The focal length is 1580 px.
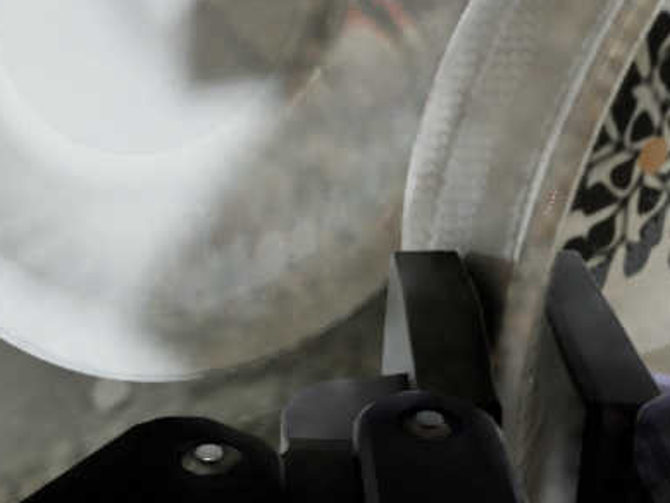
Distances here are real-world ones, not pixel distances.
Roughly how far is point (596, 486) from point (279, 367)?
326mm

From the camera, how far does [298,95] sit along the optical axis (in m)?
0.425

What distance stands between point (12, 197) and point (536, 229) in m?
0.247

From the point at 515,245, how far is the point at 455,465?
4.1 centimetres

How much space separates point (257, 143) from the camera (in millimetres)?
422

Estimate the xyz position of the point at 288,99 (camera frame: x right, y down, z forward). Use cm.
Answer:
(-1.3, -4.1, 42.5)

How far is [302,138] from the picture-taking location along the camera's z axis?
16.66 inches

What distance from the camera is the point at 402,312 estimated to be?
6.16 inches

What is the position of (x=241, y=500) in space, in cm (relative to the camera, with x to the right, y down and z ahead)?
(-0.7, 1.9, 11.7)

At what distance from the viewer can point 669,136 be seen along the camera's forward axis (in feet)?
0.766

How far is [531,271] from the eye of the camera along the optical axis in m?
0.146

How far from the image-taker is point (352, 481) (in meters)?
0.129

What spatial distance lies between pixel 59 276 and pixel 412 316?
0.230 meters

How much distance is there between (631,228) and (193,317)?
6.86 inches

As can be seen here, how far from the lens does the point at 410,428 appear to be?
127mm

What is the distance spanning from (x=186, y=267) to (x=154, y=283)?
0.039 ft

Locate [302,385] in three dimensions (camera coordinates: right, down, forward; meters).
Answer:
(-0.010, 0.040, 0.468)

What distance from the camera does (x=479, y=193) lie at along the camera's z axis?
16.8 cm
